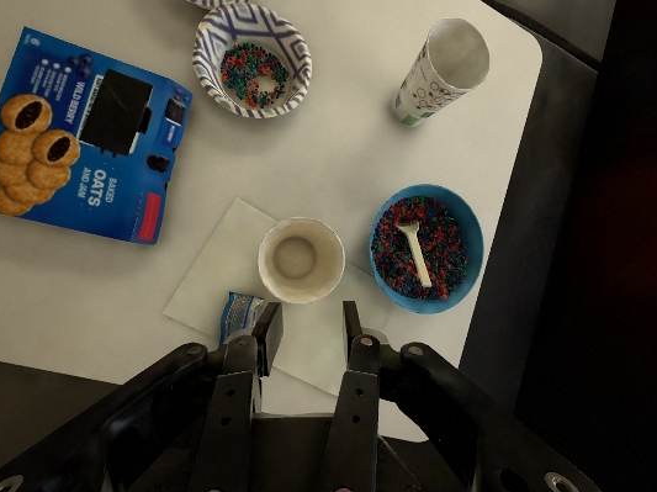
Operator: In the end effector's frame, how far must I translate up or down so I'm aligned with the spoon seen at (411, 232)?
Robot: 1.3cm up
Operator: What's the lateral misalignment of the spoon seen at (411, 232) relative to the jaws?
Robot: 12.2cm to the right
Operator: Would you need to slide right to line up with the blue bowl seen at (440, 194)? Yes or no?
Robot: Yes
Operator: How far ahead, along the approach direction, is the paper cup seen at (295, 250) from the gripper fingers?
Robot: About 20.0cm
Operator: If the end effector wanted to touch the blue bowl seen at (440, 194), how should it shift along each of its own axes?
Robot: 16.7cm to the right / 6.4cm up / 21.8cm forward
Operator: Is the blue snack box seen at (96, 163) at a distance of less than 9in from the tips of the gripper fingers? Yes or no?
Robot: No
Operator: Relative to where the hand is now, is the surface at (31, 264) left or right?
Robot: Left
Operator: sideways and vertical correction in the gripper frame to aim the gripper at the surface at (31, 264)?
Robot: 34.5cm to the left / 1.5cm down
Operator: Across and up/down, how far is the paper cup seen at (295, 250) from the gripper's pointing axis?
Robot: 4.0cm to the left / 1.5cm down
